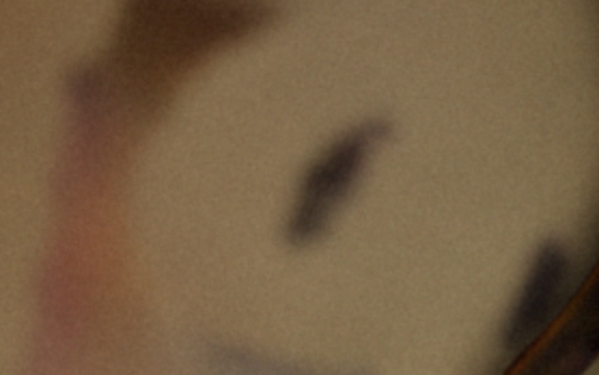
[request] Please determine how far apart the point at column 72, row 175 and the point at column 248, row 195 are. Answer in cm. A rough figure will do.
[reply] roughly 3 cm
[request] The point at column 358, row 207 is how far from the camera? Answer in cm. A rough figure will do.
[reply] 18 cm or so.
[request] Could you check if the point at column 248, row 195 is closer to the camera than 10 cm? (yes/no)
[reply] No
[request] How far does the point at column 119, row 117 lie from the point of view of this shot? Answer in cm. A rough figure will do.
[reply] The depth is 18 cm.
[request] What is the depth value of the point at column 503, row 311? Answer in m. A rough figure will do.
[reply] Looks like 0.19 m.
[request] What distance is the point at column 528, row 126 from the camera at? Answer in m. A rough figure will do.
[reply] I'd estimate 0.18 m.
